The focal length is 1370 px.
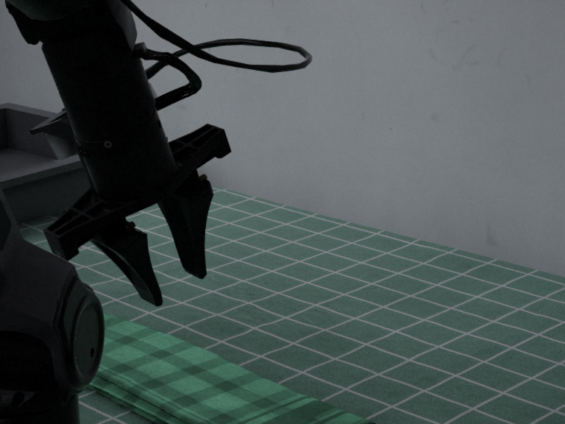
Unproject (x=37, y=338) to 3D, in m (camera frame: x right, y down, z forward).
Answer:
(-0.134, 0.069, 0.748)

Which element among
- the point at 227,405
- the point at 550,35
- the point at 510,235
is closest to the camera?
the point at 227,405

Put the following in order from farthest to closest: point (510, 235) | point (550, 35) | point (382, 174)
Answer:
point (382, 174)
point (510, 235)
point (550, 35)

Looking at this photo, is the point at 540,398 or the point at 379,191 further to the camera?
the point at 379,191

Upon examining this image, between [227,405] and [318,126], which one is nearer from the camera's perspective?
[227,405]

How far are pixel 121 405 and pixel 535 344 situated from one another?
0.353 metres

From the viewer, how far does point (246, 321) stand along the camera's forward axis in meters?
1.199

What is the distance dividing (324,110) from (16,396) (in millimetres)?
764

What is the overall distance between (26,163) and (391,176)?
512 mm

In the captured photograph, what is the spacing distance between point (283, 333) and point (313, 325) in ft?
0.103

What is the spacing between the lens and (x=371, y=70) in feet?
4.636

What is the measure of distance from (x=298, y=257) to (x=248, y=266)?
2.22 inches

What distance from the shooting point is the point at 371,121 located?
142.9 centimetres

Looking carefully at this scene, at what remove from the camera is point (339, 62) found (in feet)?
4.731

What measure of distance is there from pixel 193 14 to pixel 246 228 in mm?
284

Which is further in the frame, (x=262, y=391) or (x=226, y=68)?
(x=226, y=68)

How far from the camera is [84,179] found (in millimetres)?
1532

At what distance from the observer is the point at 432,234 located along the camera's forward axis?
1.406 m

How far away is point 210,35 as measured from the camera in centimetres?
157.0

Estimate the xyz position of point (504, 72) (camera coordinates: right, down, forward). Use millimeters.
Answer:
(211, -133, 1300)

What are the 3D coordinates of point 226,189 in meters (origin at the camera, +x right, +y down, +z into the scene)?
(-0.065, -0.026, 1.595)

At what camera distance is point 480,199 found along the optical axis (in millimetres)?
1353

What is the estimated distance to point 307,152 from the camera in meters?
1.504
